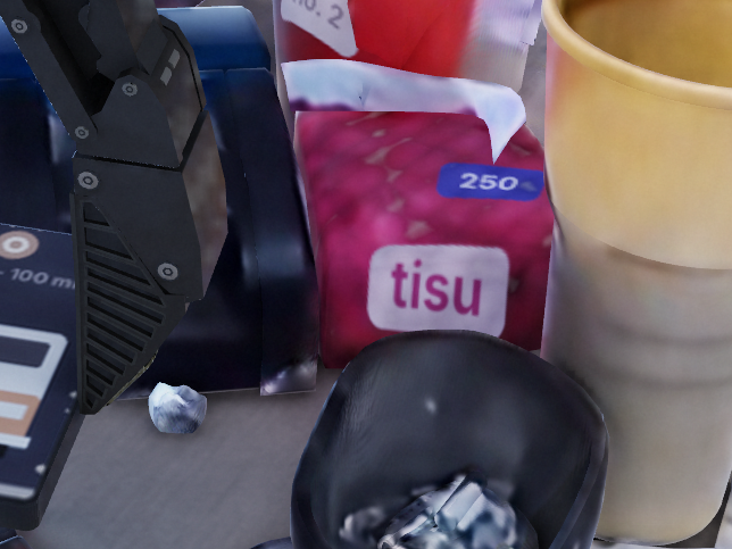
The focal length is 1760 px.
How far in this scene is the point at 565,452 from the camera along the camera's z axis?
538 millimetres

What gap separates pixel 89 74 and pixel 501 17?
424 millimetres

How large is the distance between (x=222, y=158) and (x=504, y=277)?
0.359 ft

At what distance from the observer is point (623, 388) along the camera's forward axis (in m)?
0.531

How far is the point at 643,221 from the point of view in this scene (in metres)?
0.490

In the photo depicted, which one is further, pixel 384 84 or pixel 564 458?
pixel 384 84

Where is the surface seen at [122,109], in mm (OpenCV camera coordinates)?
(-50, -34, 360)

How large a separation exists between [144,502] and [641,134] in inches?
8.12

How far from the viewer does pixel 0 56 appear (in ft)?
2.103

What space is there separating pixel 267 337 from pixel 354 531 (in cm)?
9.0

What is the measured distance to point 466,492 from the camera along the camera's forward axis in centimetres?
54.5

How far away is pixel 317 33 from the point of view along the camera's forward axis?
0.717m

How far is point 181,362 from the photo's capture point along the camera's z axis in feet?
1.987

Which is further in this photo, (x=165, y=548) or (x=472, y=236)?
(x=472, y=236)

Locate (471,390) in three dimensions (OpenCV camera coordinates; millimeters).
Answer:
(33, 36, 549)

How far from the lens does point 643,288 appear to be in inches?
20.02

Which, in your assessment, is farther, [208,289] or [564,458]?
[208,289]
